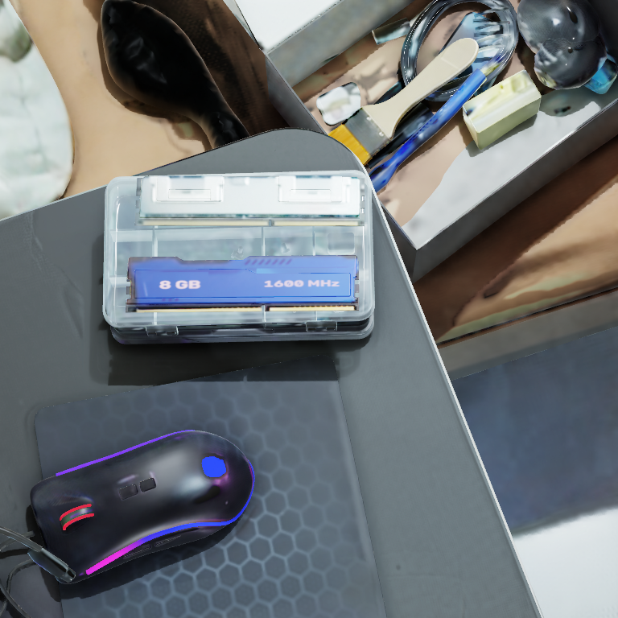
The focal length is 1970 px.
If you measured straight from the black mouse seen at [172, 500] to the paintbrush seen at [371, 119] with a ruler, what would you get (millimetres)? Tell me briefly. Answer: 531 millimetres or so.
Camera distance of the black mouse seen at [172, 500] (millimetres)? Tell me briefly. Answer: 1109 millimetres from the camera.
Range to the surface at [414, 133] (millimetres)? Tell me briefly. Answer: The camera is 1555 millimetres from the surface at [414, 133].
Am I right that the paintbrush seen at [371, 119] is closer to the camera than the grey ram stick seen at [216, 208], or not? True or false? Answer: False
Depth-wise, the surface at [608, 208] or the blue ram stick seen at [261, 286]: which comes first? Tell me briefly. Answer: Going with the blue ram stick seen at [261, 286].
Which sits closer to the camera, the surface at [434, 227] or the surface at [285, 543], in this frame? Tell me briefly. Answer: The surface at [285, 543] is in front.
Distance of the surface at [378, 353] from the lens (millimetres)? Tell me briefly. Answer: It's 1173 millimetres away.
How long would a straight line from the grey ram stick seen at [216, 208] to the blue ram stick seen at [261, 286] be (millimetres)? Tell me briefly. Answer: 56 millimetres
